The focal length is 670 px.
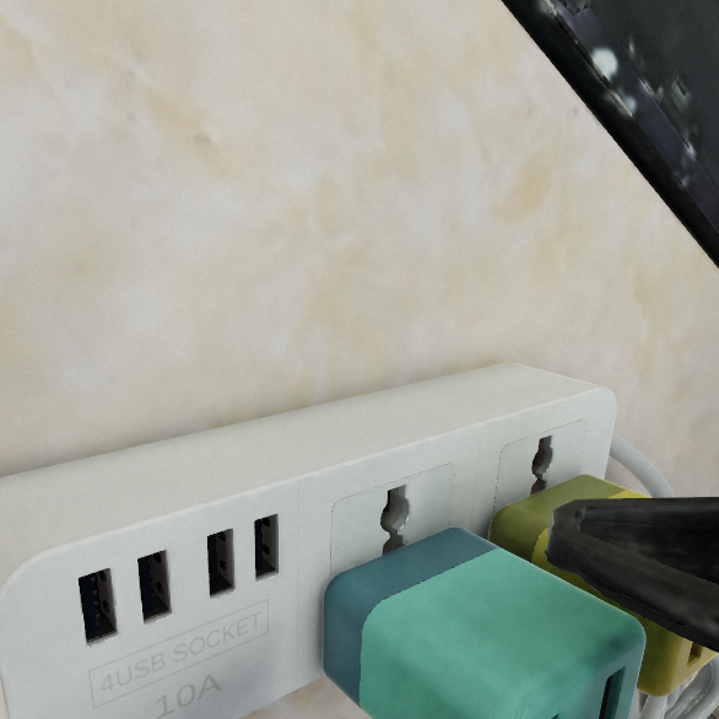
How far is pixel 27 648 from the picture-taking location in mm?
91

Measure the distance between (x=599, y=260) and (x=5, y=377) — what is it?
17.7 cm

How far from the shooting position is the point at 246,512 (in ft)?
0.368

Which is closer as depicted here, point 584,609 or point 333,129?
point 584,609

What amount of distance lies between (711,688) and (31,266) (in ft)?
1.249

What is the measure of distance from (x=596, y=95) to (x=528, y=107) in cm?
4.0

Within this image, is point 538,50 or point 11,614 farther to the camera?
point 538,50

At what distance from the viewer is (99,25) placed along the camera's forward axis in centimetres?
11.2

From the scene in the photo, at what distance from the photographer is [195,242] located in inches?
5.12

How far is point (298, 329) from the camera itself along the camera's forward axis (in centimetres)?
15.1

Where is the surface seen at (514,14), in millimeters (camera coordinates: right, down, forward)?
(39, -88, 189)

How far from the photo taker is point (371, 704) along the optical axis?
118mm

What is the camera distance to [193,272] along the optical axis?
13.1 centimetres

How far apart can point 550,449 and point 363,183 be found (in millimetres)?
79

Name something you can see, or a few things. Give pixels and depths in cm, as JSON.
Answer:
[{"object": "teal plug", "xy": [427, 660], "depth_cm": 10.7}, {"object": "white power strip", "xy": [216, 577], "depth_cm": 11.3}]

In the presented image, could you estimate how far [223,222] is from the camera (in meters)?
0.133

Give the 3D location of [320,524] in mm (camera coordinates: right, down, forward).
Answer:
(-8, 32, 124)
